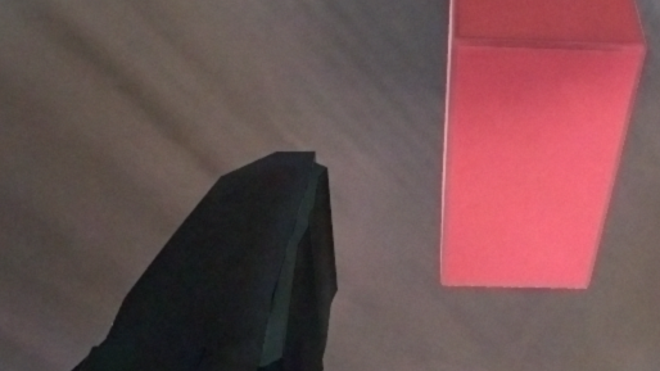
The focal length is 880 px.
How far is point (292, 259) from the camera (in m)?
0.090
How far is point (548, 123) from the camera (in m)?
0.139
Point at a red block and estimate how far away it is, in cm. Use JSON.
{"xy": [519, 212], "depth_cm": 15.3}
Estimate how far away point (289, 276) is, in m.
0.087
